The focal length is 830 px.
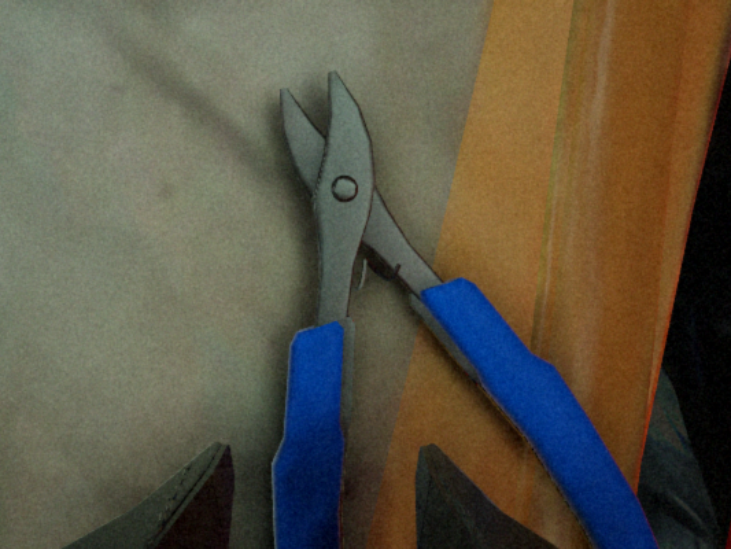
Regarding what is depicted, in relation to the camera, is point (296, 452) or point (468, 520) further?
point (296, 452)

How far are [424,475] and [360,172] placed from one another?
58 mm

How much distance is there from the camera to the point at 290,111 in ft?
0.521

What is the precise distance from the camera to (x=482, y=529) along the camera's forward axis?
9.9 cm

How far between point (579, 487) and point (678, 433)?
53.1 cm

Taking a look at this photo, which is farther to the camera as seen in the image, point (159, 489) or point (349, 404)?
point (349, 404)

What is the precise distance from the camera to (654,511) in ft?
2.347

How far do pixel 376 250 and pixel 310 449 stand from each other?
4.0 cm

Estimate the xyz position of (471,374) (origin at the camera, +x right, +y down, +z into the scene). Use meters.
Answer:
(0.021, 0.020, 0.165)

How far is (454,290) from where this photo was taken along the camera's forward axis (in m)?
0.159

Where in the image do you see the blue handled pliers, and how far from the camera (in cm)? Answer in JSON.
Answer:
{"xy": [318, 472], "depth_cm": 15.4}

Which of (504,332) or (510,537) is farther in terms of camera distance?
(504,332)

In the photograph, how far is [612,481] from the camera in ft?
0.537

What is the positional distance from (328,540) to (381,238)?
5.8 centimetres

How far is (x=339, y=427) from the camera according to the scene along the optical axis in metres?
0.157

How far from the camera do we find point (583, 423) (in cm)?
16.3

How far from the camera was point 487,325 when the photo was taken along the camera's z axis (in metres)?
0.160

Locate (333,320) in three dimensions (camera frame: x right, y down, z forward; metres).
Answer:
(-0.006, 0.009, 0.157)
